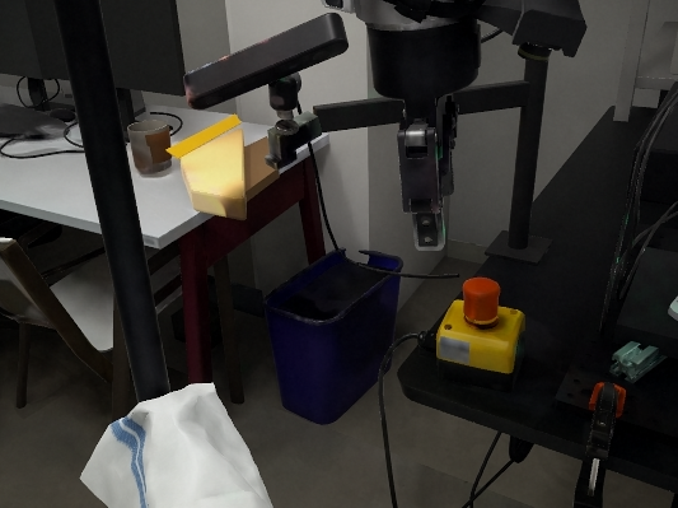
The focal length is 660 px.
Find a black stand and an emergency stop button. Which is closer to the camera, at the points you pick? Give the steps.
Black stand: at (99, 122), depth ≈ 42.1 cm
Emergency stop button: at (486, 303), depth ≈ 66.3 cm
Compare the depths: 42.1 < 66.3
Closer to the camera: black stand
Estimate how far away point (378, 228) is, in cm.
201.8
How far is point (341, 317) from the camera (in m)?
1.694
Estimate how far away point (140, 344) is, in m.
0.500
